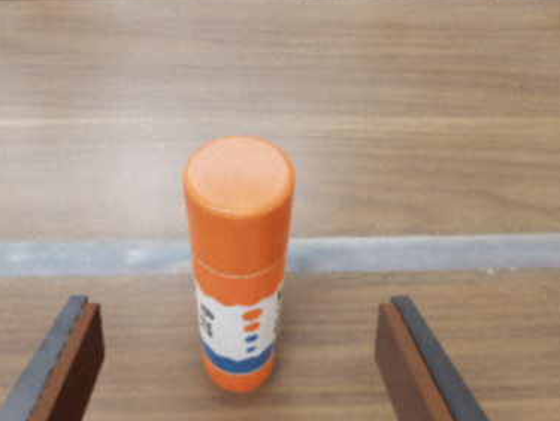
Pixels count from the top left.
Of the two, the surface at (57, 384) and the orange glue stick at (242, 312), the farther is the orange glue stick at (242, 312).
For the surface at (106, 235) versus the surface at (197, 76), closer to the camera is the surface at (106, 235).
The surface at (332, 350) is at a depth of 20 centimetres.
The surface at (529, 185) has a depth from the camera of 26 centimetres.
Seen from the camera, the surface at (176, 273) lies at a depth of 21 centimetres.
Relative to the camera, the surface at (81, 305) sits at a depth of 10 centimetres.
